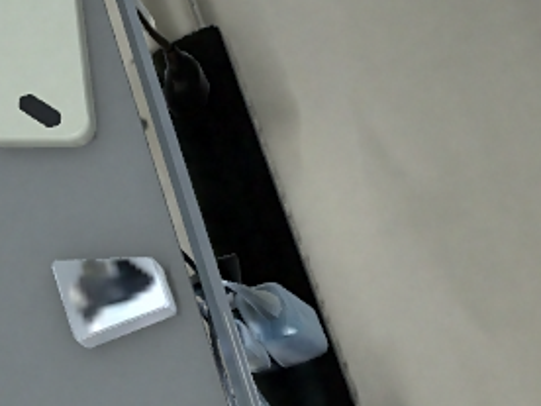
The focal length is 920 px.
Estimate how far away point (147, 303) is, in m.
0.40
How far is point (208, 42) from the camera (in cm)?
62.8
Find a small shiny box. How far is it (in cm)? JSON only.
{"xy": [97, 289], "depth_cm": 41.3}
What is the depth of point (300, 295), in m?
0.55
